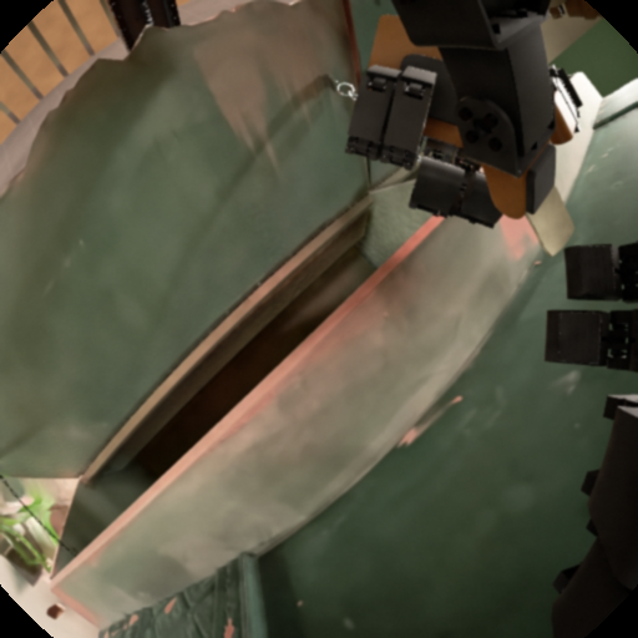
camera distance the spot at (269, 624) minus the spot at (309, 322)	-68 cm
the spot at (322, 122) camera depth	36 cm
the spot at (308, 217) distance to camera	50 cm
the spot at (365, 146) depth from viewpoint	19 cm
